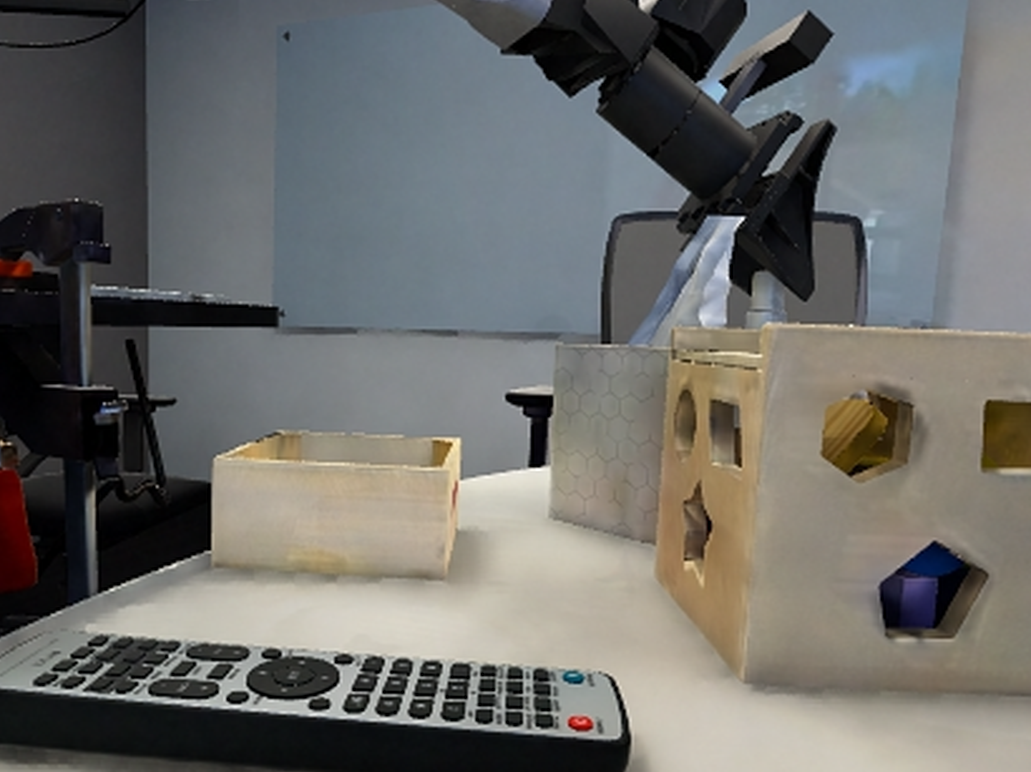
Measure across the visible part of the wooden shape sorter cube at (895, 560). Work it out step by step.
Actual size ≈ 14.1 cm
Edge pixels: (890, 691), (905, 329)
Apparent size = √((905 − 890)² + (691 − 329)²) = 362 px
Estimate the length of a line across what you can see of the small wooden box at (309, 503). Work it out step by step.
Actual size ≈ 14.0 cm
Edge pixels: (211, 499), (457, 509)
Apparent size = √((457 − 211)² + (509 − 499)²) = 246 px
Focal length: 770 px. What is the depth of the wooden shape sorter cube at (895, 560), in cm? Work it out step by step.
Distance from the camera = focal length × actual size ÷ apparent size = 770 × 14.1 ÷ 362 = 30.0 cm
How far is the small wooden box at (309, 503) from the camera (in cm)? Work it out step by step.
Distance from the camera = focal length × actual size ÷ apparent size = 770 × 14.0 ÷ 246 = 43.8 cm
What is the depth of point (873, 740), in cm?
26.6
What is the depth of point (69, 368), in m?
0.375
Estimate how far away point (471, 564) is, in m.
0.457
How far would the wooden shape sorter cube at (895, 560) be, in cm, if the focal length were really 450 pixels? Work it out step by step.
Distance from the camera = focal length × actual size ÷ apparent size = 450 × 14.1 ÷ 362 = 17.5 cm
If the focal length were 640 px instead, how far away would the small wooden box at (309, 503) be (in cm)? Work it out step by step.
Distance from the camera = focal length × actual size ÷ apparent size = 640 × 14.0 ÷ 246 = 36.4 cm
